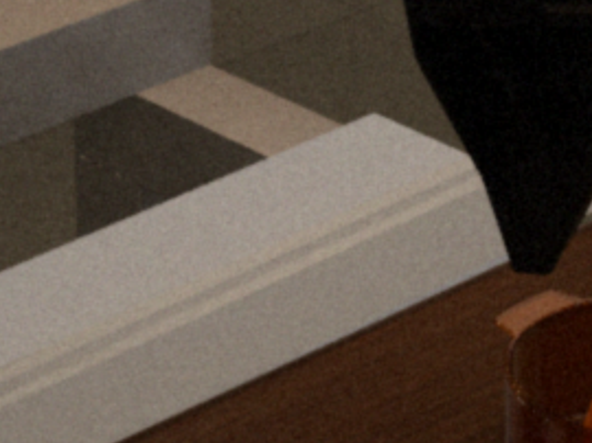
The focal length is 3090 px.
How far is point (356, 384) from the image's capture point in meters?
0.951

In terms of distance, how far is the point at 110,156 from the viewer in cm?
123.0

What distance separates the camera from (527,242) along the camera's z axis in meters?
0.793

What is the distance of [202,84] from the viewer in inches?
47.73

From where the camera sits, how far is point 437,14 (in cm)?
75.9

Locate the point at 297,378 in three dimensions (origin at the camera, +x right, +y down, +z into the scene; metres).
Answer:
(0.000, 0.048, 0.954)

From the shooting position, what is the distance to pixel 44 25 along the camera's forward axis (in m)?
1.164

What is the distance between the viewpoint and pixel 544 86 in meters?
0.767

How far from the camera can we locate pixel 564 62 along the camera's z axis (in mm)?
759

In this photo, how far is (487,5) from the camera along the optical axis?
746 millimetres

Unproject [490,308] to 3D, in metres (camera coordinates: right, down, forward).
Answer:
(0.062, 0.028, 0.994)
